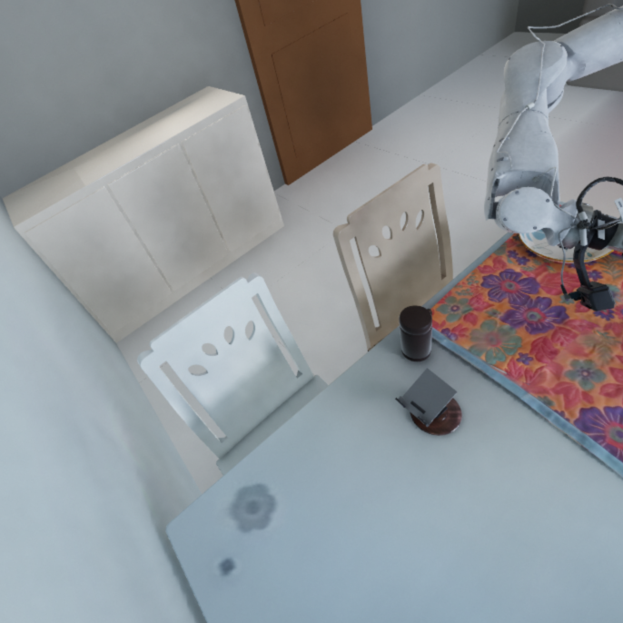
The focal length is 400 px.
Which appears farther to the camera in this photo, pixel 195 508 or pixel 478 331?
pixel 478 331

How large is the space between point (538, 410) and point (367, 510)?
37.9cm

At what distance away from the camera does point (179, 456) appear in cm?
170.3

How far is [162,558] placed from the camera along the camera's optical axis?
30.26 inches

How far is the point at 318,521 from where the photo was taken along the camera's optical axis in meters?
0.788

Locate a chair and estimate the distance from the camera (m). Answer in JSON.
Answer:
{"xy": [268, 388], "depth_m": 1.211}

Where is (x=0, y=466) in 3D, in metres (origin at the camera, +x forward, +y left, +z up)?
(0.456, 0.375, -0.186)

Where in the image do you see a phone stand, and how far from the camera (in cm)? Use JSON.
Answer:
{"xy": [429, 390], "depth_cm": 83.9}

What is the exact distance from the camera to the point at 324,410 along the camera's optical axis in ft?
3.039

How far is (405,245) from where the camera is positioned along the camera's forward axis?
4.091 feet

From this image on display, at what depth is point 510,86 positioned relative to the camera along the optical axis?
0.810 meters

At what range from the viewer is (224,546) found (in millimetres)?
783

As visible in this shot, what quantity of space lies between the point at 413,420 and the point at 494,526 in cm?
21.0

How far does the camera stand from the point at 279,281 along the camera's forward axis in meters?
2.309

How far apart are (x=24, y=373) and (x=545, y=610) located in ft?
3.027

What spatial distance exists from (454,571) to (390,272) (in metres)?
0.760

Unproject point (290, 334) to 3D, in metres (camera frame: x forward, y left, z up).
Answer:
(1.170, 0.070, -0.063)

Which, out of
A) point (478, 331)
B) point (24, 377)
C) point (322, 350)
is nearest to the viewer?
point (24, 377)
